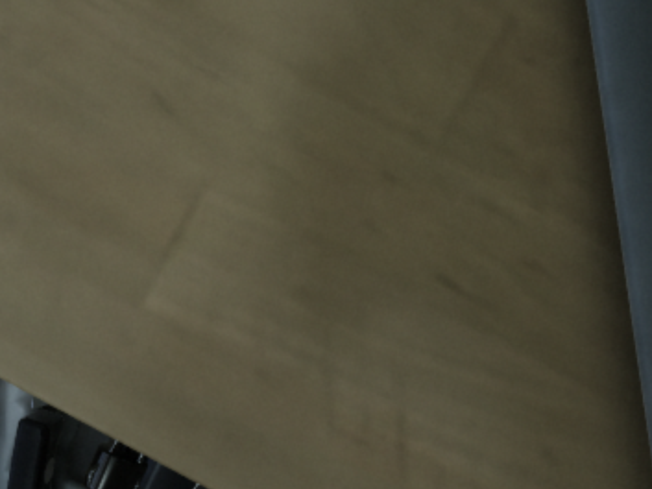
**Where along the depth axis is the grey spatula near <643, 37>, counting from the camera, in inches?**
That's 10.2 in.

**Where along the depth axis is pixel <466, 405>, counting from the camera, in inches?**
That's 11.1 in.

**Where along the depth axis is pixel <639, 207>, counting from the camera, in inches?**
That's 10.4 in.

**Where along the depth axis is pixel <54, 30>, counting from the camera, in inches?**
That's 10.7 in.

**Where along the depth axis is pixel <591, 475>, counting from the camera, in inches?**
That's 11.1 in.

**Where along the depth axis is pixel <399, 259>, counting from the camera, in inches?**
That's 10.9 in.

